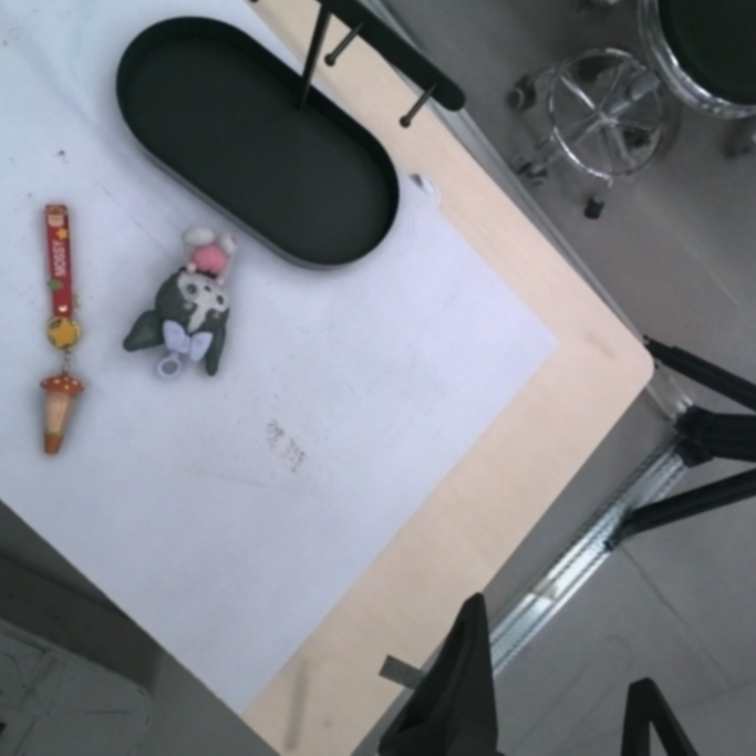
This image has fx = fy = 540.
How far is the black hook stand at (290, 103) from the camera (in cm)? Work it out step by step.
Actual size: about 26.6 cm
Edge pixels: (174, 17), (398, 183)
Size in pixels = sqrt((398 - 174)^2 + (183 - 17)^2) = 279 px
Distance from the camera = focal length * actual size / size in pixels = 540 * 26.6 / 279 = 51.5 cm
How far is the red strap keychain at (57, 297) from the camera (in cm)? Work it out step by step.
Actual size: about 20.4 cm
Edge pixels: (53, 204), (64, 432)
Size in pixels = sqrt((64 - 53)^2 + (432 - 204)^2) = 228 px
Distance from the camera = focal length * actual size / size in pixels = 540 * 20.4 / 228 = 48.3 cm
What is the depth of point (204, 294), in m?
0.468
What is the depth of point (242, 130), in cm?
53.8
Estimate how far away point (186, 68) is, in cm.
53.1
